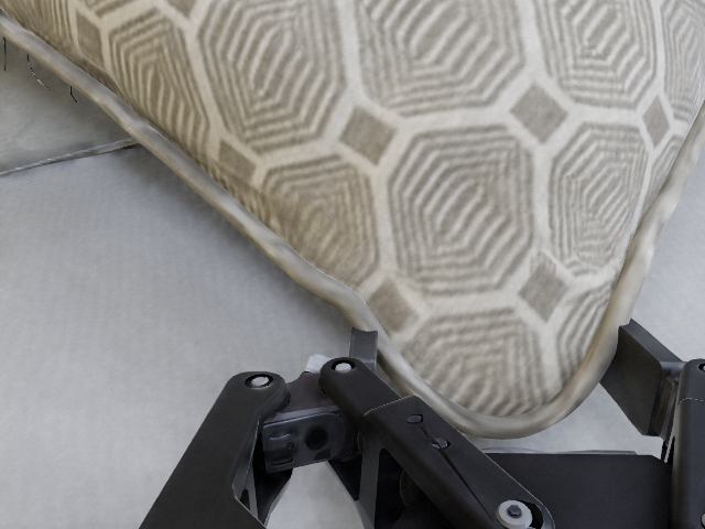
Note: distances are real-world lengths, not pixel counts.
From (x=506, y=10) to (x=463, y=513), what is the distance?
118 millimetres

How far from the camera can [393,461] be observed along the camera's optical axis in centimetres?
9.5

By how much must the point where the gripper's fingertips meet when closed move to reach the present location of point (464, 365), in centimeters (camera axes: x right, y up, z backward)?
(-0.9, -1.0, 2.4)

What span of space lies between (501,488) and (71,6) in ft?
0.593

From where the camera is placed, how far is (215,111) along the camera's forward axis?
14.3 cm

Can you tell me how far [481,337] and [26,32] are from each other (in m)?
0.187

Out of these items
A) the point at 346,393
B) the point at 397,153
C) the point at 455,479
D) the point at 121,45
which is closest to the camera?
the point at 455,479

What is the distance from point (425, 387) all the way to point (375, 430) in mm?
51

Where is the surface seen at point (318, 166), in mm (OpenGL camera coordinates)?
(-9, 27, -138)

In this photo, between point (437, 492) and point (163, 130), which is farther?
point (163, 130)

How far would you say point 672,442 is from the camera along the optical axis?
96 mm

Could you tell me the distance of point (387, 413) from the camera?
9.2cm

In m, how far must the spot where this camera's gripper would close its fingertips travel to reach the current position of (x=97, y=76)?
0.152

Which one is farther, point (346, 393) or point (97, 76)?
point (97, 76)

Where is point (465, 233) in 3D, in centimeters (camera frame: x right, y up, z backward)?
(3.1, 0.8, -13.5)

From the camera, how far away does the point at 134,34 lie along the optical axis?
14.7 cm

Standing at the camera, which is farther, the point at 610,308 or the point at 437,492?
the point at 610,308

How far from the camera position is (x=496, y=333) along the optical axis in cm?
14.0

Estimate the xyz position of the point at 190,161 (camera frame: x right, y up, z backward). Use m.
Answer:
(-0.052, 0.033, -0.161)

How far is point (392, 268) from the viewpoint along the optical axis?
5.47 inches

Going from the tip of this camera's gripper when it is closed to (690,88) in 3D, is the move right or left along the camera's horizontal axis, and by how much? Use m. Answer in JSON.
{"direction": "right", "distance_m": 0.064}

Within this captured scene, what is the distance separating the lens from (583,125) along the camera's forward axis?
0.130 m

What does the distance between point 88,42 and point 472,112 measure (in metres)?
0.124

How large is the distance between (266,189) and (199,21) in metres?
0.048

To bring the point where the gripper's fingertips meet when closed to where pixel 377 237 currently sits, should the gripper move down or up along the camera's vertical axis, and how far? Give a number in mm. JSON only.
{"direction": "up", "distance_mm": 26}

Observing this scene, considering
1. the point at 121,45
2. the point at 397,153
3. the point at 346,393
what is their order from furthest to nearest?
the point at 121,45, the point at 397,153, the point at 346,393

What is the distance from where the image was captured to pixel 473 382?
14.3 cm
